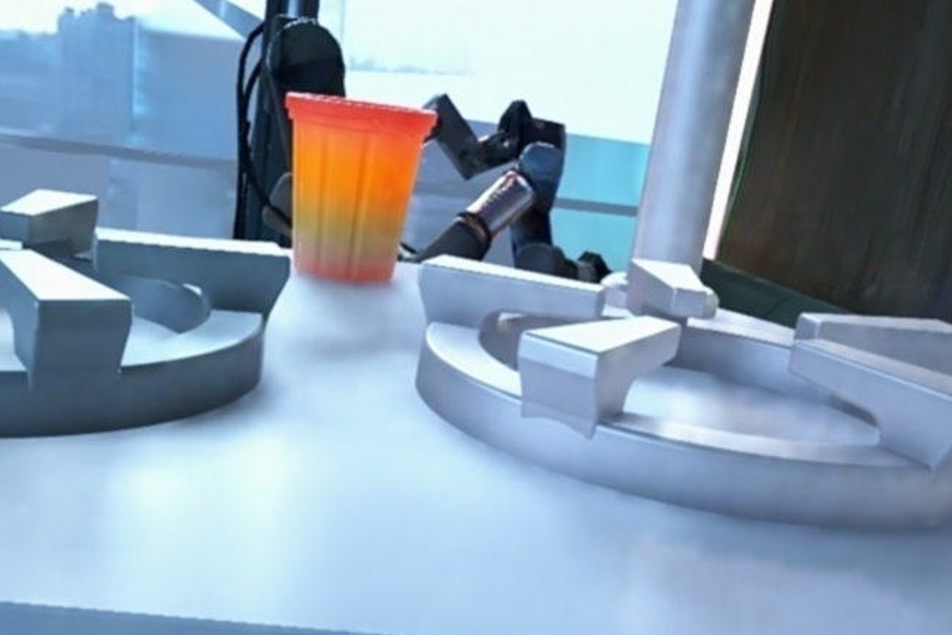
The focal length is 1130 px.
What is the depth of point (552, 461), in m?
0.220
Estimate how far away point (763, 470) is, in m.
0.206
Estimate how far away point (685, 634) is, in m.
0.161
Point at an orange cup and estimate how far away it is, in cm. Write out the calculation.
Position in the image: (348, 223)
Edge pixels: (339, 279), (362, 101)
Size in the image = sqrt((362 - 339)^2 + (279 - 101)^2) = 179 px
Actual size ≈ 5.8 cm
Distance = focal length * actual size / size in the image = 1130 * 5.8 / 179 = 36.6 cm
